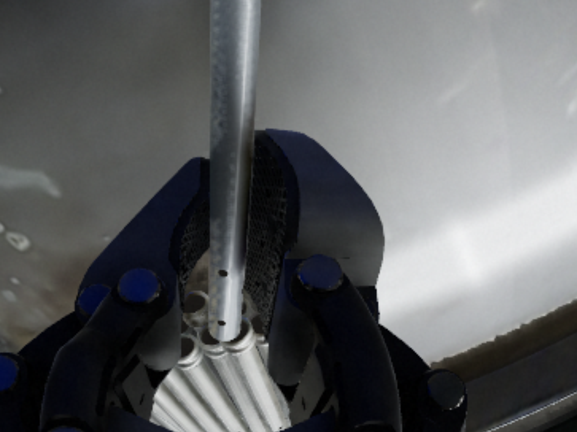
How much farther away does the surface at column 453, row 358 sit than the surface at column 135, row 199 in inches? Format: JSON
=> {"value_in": 3.5}
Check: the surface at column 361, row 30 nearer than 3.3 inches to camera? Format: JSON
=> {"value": false}
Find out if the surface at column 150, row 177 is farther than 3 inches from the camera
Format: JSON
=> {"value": true}
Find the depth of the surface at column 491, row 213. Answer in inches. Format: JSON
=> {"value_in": 7.8}
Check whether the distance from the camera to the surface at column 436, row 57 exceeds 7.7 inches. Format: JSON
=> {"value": false}
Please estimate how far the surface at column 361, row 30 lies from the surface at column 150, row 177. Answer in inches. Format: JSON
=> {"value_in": 3.6}
